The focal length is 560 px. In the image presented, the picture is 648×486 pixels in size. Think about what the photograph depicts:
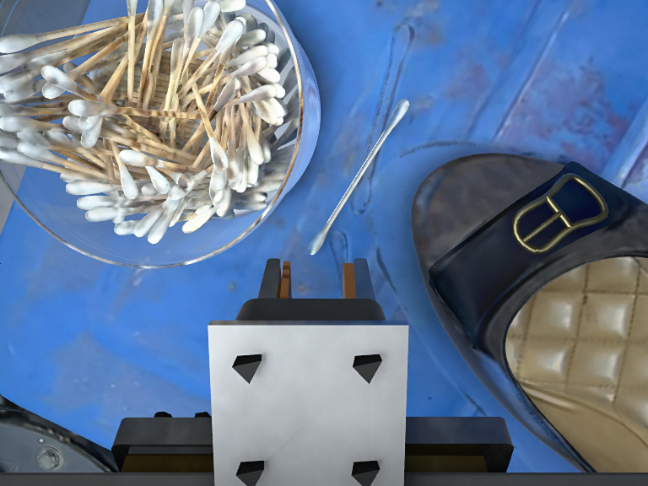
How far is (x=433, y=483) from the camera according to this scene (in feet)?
0.303

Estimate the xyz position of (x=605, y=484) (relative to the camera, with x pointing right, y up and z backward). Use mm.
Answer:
(46, -40, -92)

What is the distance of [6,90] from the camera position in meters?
0.154

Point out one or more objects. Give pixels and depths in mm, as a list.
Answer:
- cotton swab [394, 116]: 212 mm

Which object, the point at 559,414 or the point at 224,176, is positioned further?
the point at 559,414

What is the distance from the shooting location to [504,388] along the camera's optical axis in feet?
0.630

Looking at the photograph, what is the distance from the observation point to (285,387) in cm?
7.7

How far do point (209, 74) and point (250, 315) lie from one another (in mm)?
131

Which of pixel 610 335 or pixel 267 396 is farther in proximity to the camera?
pixel 610 335

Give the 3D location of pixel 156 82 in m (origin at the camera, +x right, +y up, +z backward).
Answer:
(-0.059, 0.057, -0.198)

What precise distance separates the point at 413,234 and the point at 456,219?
0.017 m

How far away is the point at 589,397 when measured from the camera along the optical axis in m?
0.227

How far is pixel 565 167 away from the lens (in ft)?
0.639

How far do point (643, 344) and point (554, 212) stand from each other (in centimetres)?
8.0

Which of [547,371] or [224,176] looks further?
[547,371]

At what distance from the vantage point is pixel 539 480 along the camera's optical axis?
93 mm

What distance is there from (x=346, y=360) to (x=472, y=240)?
0.398 ft

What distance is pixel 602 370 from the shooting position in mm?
223
